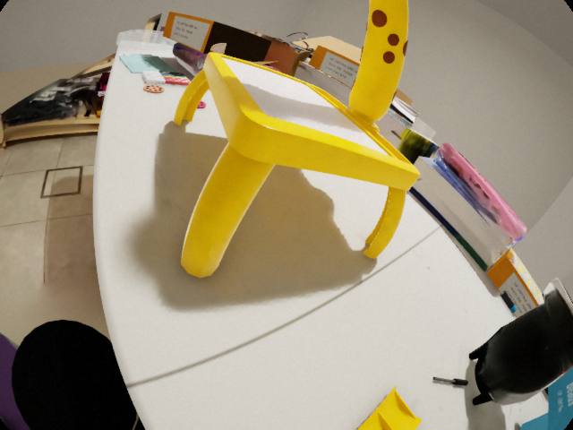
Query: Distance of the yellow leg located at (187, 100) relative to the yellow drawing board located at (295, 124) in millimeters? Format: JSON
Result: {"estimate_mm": 176}
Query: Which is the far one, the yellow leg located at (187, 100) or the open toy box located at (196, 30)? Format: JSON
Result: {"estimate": "open toy box"}
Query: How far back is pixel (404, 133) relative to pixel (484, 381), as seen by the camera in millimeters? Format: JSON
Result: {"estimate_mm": 260}
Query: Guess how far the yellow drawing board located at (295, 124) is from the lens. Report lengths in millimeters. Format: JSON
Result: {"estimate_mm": 112}
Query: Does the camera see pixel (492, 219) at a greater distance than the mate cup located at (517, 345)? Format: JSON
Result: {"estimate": true}
